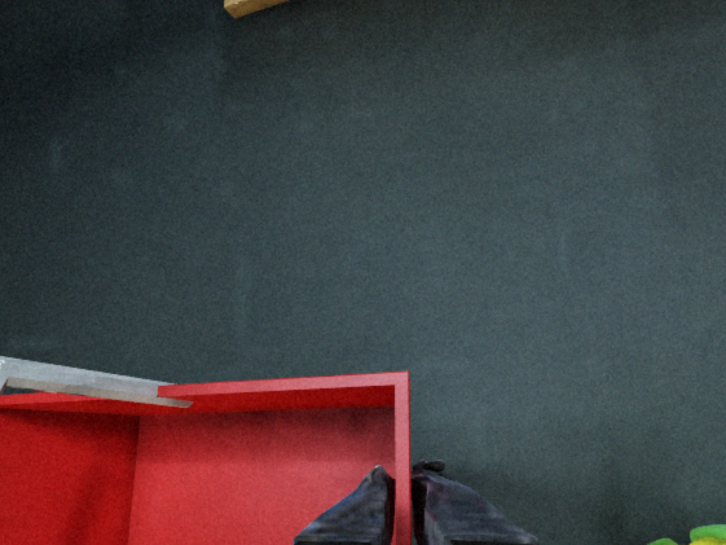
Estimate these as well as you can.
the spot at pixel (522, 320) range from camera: 201 mm
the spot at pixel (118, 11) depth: 320 mm
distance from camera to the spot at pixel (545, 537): 183 mm
